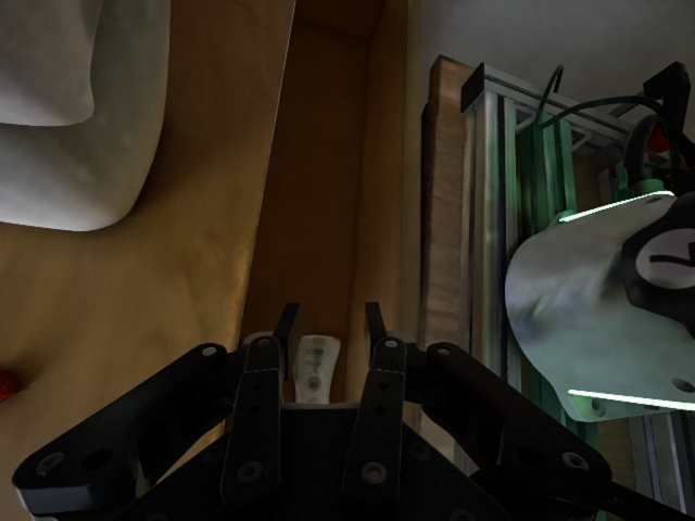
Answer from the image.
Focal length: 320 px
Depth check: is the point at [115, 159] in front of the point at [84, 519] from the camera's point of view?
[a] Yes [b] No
b
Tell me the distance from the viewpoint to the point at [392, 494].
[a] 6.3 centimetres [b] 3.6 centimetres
a
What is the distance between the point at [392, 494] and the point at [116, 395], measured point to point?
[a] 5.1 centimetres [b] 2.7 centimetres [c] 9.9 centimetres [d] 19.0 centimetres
d
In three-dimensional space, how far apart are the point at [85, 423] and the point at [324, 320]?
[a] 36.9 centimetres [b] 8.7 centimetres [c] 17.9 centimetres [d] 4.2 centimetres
a
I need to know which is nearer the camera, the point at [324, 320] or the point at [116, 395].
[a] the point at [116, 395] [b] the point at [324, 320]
a
